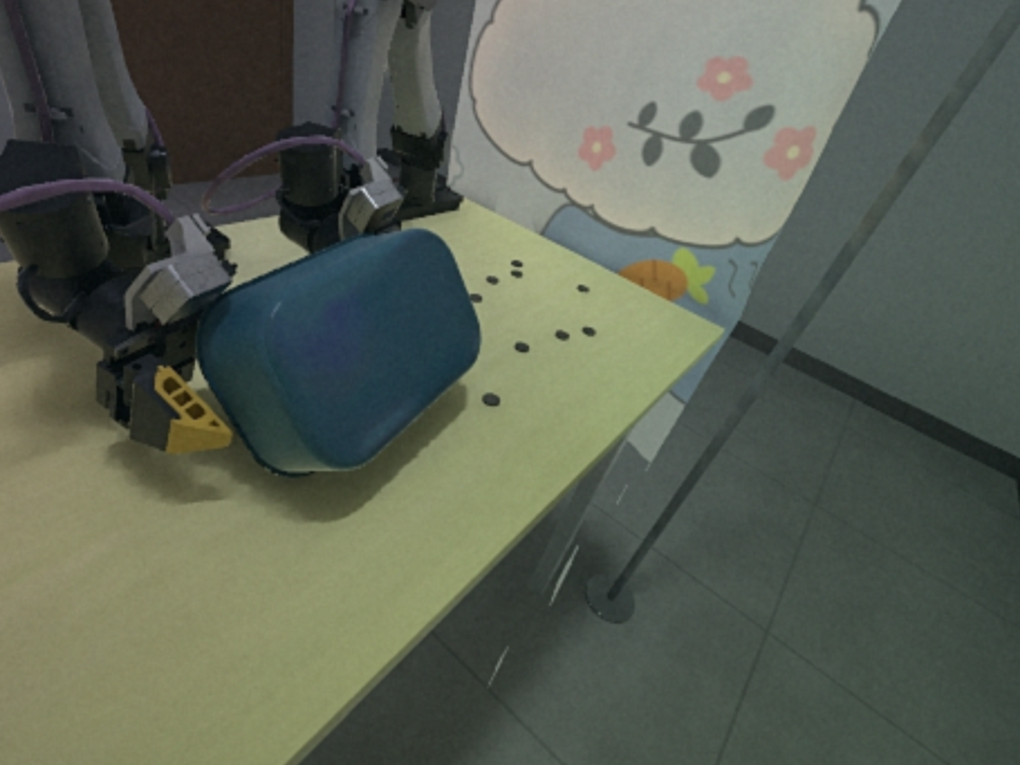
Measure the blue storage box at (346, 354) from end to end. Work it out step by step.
Actual size ~ 23.2 cm
Edge pixels: (222, 408), (470, 302)
Apparent size = sqrt((470 - 222)**2 + (408 - 302)**2) = 270 px
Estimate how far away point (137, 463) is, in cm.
40.9
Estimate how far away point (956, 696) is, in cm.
124.3
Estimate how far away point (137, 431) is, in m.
0.364
